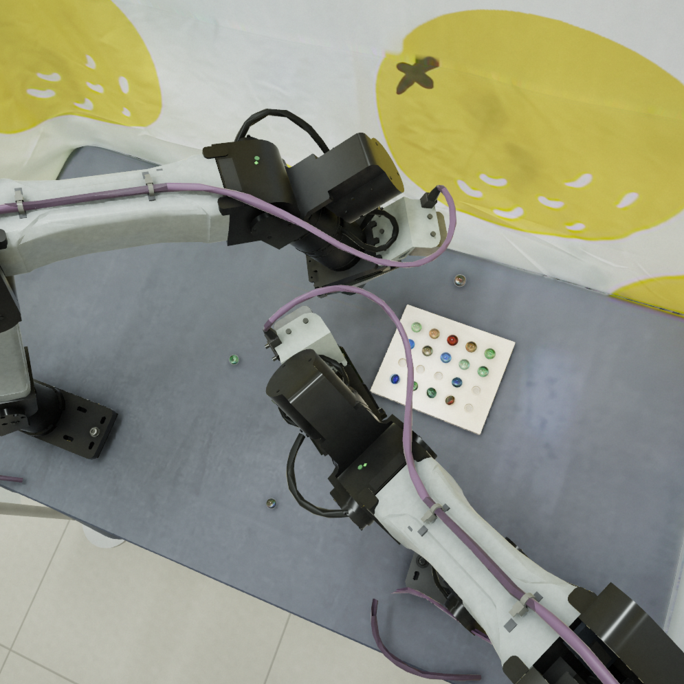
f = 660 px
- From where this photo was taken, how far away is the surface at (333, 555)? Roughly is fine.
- 31 inches.
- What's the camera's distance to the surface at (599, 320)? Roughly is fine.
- 32 inches.
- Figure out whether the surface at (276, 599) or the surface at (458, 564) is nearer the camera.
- The surface at (458, 564).
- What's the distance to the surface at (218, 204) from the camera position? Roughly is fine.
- 21 inches.
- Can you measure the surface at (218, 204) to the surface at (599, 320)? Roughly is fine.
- 20 inches.
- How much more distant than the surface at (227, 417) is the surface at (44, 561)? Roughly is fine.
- 29 inches.
